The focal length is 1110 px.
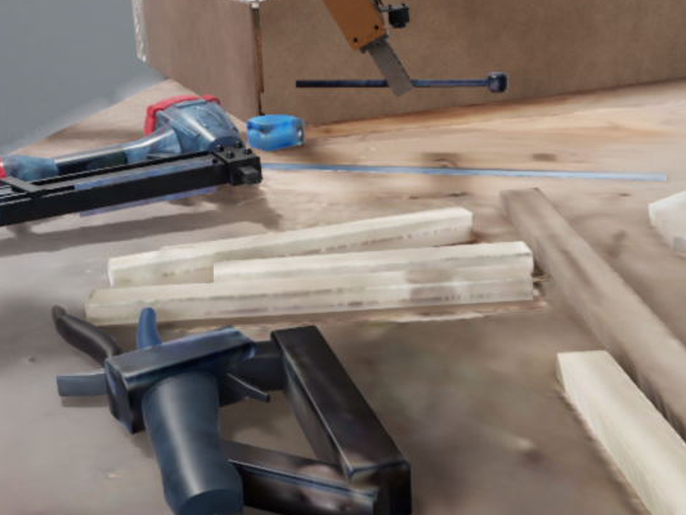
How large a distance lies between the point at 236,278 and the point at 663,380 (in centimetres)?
37.3

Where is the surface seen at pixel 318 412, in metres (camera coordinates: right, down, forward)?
(-0.014, 0.089, 0.636)

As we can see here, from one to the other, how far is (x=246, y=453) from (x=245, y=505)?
28 mm

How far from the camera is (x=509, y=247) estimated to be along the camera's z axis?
949mm

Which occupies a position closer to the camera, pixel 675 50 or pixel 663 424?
pixel 663 424

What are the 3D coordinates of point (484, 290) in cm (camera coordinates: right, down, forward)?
(11.2, 2.6, 87.8)

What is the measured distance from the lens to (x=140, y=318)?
0.841 metres

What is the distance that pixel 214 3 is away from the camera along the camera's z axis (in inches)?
64.22

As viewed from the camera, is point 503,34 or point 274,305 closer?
point 274,305

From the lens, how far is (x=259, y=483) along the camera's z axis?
0.595 metres

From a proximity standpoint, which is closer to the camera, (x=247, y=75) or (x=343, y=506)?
(x=343, y=506)

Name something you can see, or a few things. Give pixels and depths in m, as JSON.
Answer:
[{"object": "long metal ruler", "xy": [537, 171], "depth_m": 1.250}, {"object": "thin dark rod", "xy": [494, 80], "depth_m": 1.314}, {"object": "short light wood offcut", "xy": [667, 456], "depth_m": 0.602}]

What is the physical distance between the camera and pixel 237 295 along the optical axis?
869 mm

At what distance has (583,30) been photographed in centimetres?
167.5

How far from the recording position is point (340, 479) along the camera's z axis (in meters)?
0.579

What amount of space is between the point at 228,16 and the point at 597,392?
103.8 cm

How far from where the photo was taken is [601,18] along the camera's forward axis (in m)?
1.681

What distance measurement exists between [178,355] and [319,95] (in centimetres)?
88.9
